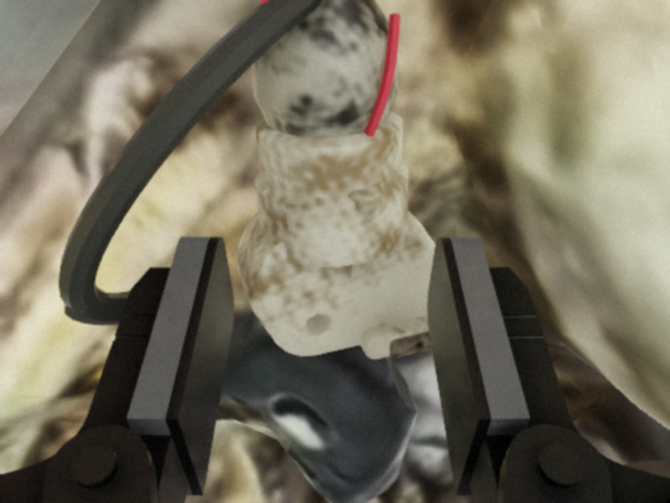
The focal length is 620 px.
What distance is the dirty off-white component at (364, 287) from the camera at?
5.2 in.
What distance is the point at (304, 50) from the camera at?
4.0 in.
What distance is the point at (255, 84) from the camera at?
4.5 in.
